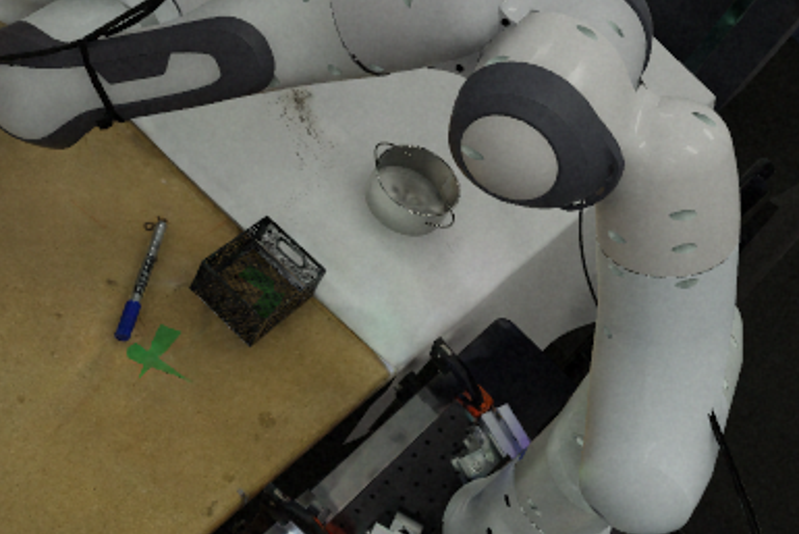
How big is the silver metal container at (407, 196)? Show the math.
True span ≈ 12.7 cm
Edge pixels: (367, 179), (458, 202)
Apparent span = sqrt((458 - 367)^2 + (202 - 179)^2) = 94 px
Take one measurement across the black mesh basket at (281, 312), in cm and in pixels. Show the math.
True span ≈ 11.2 cm
Edge pixels: (224, 245), (292, 313)
Apparent span = sqrt((292 - 224)^2 + (313 - 245)^2) = 96 px
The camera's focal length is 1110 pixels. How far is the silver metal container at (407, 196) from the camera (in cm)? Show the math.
Distance from the camera = focal length * true span / apparent span = 1110 * 12.7 / 94 = 150.0 cm
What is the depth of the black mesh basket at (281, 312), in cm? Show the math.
Distance from the camera = focal length * true span / apparent span = 1110 * 11.2 / 96 = 129.5 cm
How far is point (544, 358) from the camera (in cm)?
145.4
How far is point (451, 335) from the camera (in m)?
1.450
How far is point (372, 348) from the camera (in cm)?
134.3
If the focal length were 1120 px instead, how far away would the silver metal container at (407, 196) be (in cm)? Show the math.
Distance from the camera = focal length * true span / apparent span = 1120 * 12.7 / 94 = 151.3 cm
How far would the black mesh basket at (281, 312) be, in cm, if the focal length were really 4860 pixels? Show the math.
Distance from the camera = focal length * true span / apparent span = 4860 * 11.2 / 96 = 567.0 cm
